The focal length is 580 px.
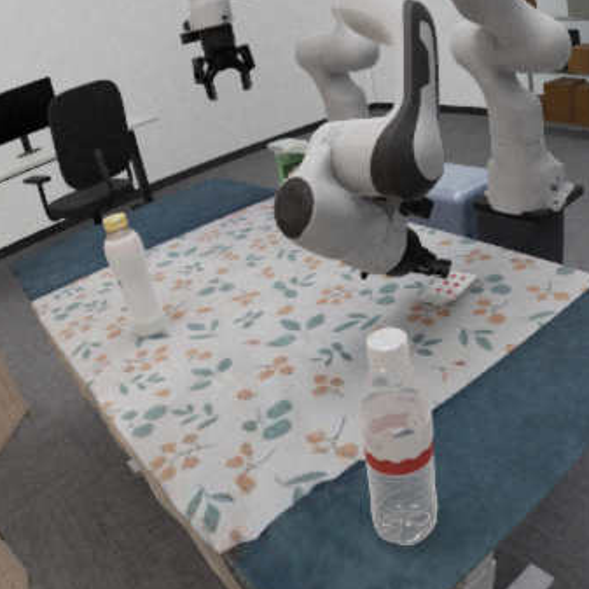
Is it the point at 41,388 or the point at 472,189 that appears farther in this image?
the point at 41,388

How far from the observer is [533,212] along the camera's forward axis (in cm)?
107.8

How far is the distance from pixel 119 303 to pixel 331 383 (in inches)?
21.22

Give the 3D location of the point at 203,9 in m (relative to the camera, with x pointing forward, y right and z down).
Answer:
(1.094, -0.186, -0.596)

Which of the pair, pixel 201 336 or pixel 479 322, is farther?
pixel 201 336

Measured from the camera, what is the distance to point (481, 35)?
38.64 inches

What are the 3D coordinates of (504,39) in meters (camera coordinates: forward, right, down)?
(0.917, 0.378, -0.456)

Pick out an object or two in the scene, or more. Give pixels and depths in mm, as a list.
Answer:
- clear water bottle [392, 409]: 426 mm
- white bottle [144, 320]: 942 mm

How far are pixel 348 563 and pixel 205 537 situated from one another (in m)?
0.15

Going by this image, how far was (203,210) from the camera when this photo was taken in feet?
5.01

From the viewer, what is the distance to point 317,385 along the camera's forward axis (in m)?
0.76

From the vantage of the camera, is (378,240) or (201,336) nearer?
(378,240)

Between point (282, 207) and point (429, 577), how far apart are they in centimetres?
43.2

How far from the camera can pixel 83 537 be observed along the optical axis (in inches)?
59.95

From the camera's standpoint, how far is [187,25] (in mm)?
1167

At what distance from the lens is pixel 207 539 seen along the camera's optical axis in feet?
1.82

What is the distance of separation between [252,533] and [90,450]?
5.016ft

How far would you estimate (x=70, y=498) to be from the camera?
66.06 inches
